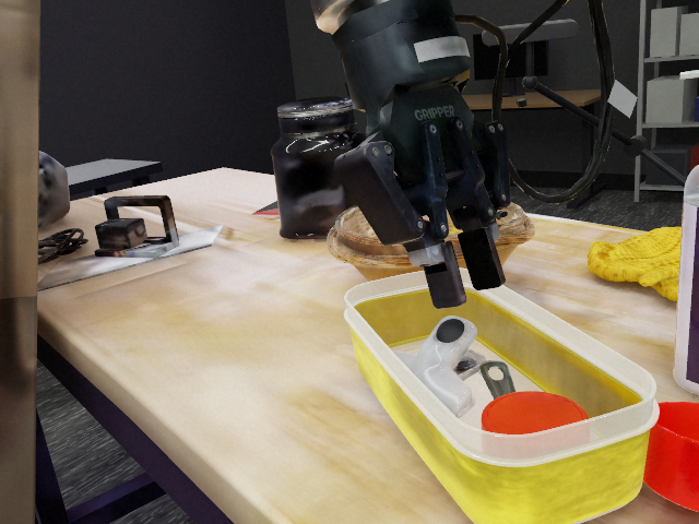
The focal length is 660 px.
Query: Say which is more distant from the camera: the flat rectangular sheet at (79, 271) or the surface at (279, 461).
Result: The flat rectangular sheet at (79, 271).
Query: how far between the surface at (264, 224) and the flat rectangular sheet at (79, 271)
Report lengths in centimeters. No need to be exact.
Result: 28 cm.
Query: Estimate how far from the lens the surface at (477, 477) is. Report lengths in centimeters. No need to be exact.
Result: 32 cm.
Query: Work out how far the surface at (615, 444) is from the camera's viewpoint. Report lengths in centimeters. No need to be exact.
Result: 32 cm.
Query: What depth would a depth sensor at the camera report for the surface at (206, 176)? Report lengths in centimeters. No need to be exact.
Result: 146 cm.
